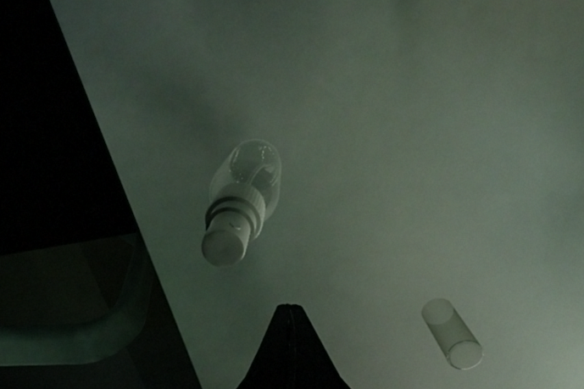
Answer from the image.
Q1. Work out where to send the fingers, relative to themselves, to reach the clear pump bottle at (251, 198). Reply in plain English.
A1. The move is 1.2 cm to the left, 2.2 cm up and 3.9 cm forward.

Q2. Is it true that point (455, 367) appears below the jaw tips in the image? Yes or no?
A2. Yes.

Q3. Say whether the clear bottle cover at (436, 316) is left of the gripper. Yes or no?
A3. no

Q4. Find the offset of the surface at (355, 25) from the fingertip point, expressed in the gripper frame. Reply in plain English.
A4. 4.3 cm to the right, 8.6 cm up and 13.3 cm forward in the gripper frame.

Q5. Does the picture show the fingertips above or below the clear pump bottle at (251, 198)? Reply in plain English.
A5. In the picture, the fingertips are below the clear pump bottle at (251, 198).

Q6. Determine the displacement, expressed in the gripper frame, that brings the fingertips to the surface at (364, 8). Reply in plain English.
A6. I'd say 4.8 cm to the right, 9.5 cm up and 13.3 cm forward.

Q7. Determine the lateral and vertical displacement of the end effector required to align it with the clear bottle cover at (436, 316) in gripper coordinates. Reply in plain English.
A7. The alignment correction needed for the clear bottle cover at (436, 316) in the gripper frame is 10.6 cm to the right and 9.8 cm down.

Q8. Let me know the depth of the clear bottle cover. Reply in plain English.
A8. It's 22.6 cm away.

